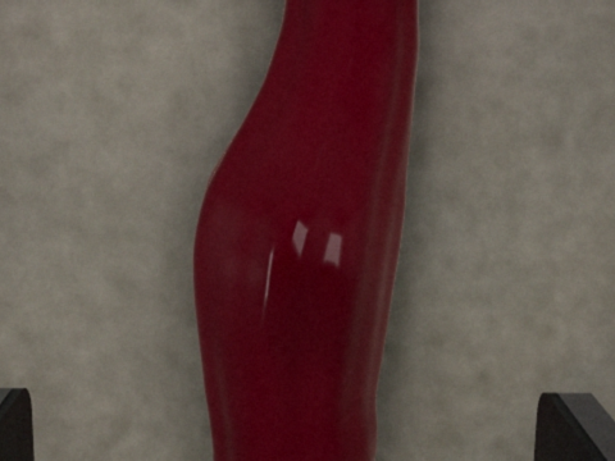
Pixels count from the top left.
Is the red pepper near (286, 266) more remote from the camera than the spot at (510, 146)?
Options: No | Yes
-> No
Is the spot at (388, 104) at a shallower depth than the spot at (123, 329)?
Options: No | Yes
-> Yes
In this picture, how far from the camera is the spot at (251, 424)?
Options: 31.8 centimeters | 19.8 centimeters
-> 19.8 centimeters
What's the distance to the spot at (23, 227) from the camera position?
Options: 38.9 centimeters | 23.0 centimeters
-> 23.0 centimeters
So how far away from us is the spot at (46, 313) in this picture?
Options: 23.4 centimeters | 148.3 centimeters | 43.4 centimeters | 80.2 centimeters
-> 23.4 centimeters
